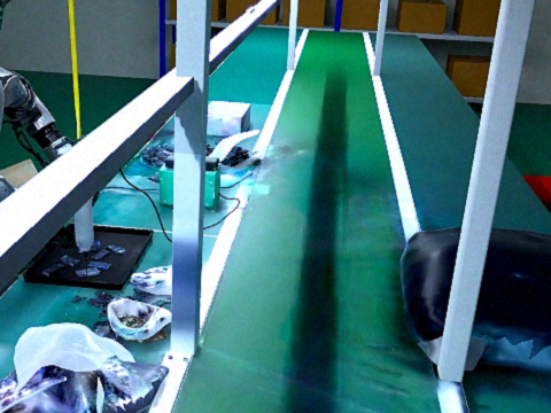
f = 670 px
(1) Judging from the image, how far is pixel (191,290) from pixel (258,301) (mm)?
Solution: 244 millimetres.
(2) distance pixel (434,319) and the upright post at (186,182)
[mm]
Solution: 472 millimetres.
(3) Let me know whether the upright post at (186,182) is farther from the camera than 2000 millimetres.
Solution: No.
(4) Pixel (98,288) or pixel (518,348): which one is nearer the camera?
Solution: Pixel (518,348).
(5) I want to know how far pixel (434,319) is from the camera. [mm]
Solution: 1105 millimetres.
